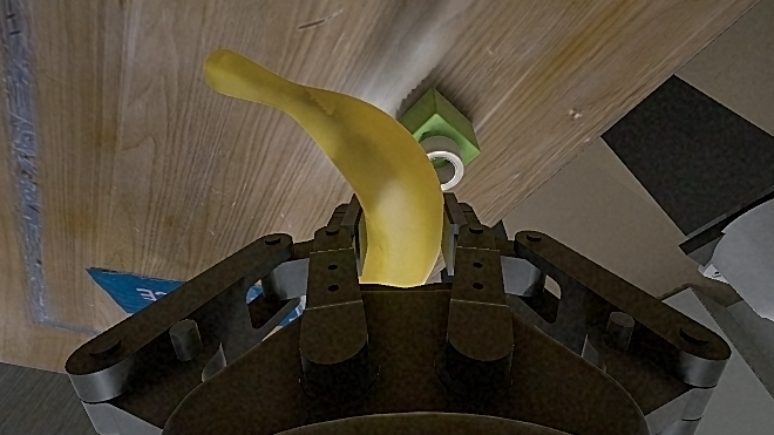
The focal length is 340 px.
**What movement along the gripper's own three axes takes its tips to the green block at <427, 121> (cm)?**
right by 2.0 cm, up by 2.5 cm and forward by 12.7 cm

